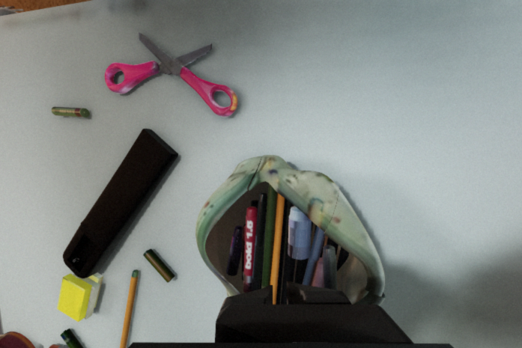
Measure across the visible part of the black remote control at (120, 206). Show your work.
Actual size ≈ 4.6 cm
Endpoints: (101, 194), (136, 217)
Size in pixels = sqrt((136 - 101)^2 + (217 - 194)^2) = 42 px
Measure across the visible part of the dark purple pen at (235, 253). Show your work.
Actual size ≈ 5.0 cm
Endpoints: (231, 276), (240, 225)
Size in pixels = sqrt((240 - 231)^2 + (276 - 225)^2) = 52 px
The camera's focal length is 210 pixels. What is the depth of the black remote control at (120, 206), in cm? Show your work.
Distance from the camera = focal length * actual size / size in pixels = 210 * 4.6 / 42 = 23.0 cm
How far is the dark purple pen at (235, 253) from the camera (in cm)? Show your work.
Distance from the camera = focal length * actual size / size in pixels = 210 * 5.0 / 52 = 20.2 cm
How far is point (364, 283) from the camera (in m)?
0.157
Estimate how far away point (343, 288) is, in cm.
17.9
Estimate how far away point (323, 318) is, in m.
0.083
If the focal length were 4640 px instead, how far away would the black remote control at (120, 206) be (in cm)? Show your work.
Distance from the camera = focal length * actual size / size in pixels = 4640 * 4.6 / 42 = 508.2 cm
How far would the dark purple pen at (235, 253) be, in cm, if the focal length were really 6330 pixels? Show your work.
Distance from the camera = focal length * actual size / size in pixels = 6330 * 5.0 / 52 = 608.7 cm
